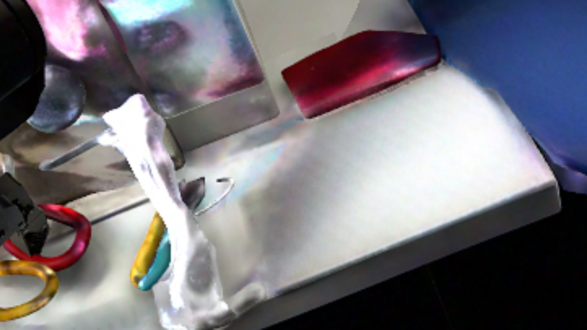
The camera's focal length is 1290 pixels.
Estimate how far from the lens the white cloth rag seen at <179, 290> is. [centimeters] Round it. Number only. 95
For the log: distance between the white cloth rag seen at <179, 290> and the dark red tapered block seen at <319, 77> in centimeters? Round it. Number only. 23
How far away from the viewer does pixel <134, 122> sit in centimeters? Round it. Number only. 100
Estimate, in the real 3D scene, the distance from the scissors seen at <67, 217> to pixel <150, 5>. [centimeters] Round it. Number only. 19
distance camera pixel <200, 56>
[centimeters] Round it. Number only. 100
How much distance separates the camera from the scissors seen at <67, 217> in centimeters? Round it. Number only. 104
